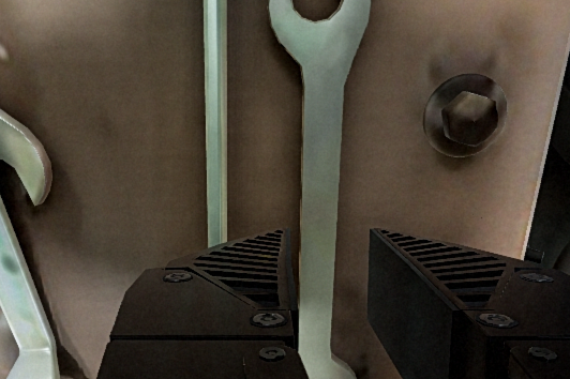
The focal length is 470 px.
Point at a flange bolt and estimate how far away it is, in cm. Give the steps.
Location: (478, 110)
Edge pixels: (441, 111), (498, 126)
Apparent size = sqrt((498 - 441)**2 + (126 - 111)**2) = 59 px
Real size ~ 1.7 cm
Depth = focal length * real size / apparent size = 470 * 1.7 / 59 = 13.5 cm
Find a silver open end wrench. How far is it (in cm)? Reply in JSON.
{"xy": [320, 76], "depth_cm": 13.4}
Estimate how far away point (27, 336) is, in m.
0.17
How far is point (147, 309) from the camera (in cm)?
7.1
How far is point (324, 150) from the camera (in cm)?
14.2
